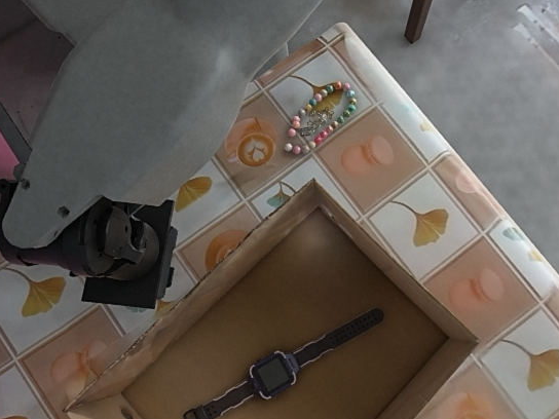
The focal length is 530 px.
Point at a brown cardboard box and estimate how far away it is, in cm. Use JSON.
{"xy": [348, 395], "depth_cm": 58.6}
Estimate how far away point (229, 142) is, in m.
0.65
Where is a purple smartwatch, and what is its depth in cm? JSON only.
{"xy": [283, 369], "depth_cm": 57.5}
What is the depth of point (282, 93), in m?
0.66
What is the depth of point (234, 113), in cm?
39.9
